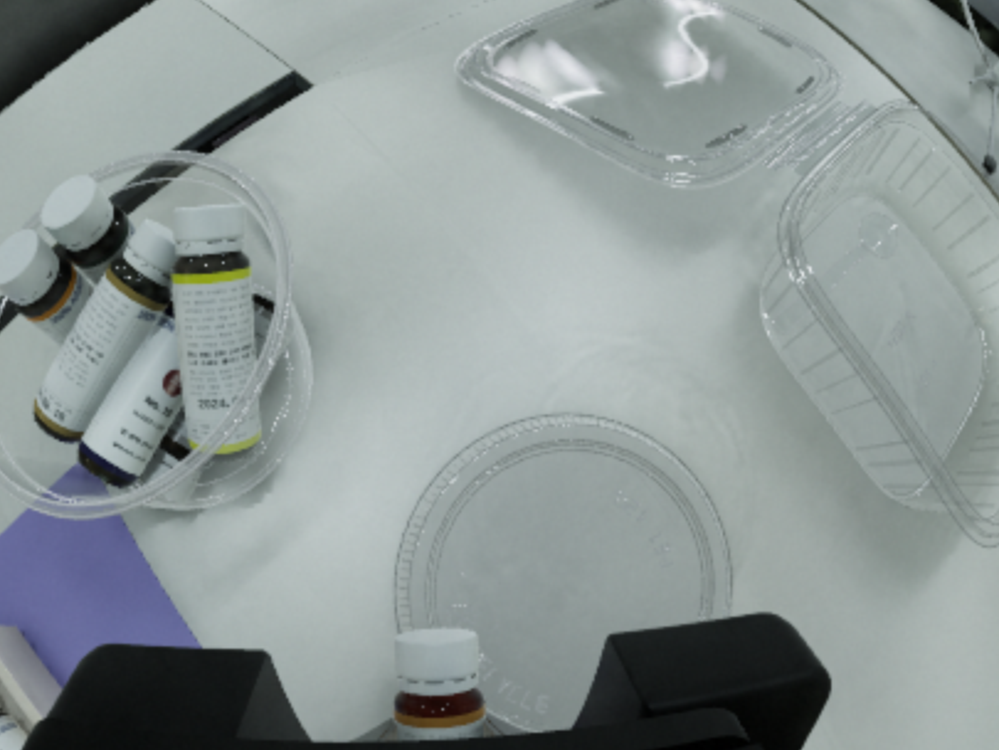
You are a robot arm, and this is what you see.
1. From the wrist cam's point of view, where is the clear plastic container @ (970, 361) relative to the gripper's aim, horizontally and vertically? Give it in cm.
28.4 cm right / 9.2 cm up
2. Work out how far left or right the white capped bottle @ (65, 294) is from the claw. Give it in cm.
11.7 cm left
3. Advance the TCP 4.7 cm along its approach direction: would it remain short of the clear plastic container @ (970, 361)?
yes
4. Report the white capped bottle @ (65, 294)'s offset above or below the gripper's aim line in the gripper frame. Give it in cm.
11.3 cm up
